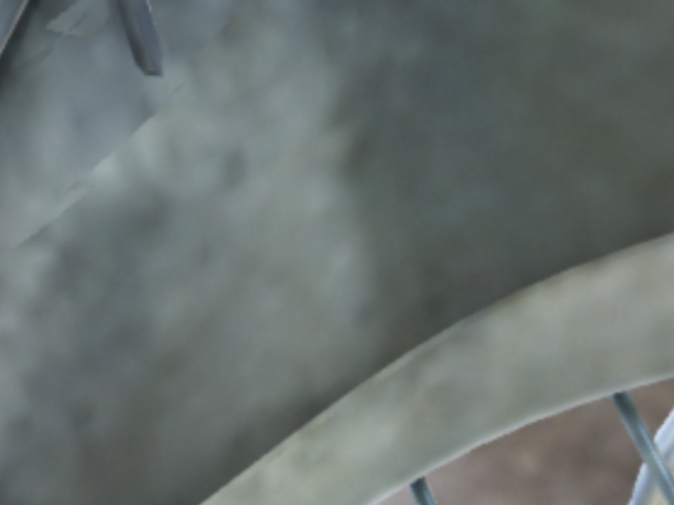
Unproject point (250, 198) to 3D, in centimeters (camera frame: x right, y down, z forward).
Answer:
(-1.0, -0.6, 44.5)

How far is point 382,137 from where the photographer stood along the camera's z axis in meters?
0.455

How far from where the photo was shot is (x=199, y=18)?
436 mm

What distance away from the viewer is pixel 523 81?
0.460 meters

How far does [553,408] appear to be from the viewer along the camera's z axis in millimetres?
493

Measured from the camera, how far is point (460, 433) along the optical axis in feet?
1.595

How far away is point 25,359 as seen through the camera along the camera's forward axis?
17.11 inches

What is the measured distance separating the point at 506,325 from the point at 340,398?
2.5cm

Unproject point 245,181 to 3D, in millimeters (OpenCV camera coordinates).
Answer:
(-11, -8, 443)

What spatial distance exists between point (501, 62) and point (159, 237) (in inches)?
1.98

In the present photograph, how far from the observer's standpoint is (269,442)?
466mm

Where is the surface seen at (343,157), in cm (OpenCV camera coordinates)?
(0.1, -1.2, 45.2)

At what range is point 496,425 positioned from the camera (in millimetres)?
490

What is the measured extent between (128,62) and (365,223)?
4.1 cm

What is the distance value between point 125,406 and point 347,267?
36 mm

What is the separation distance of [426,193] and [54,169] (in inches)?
2.08

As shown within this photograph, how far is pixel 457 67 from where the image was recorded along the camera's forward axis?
45.4cm
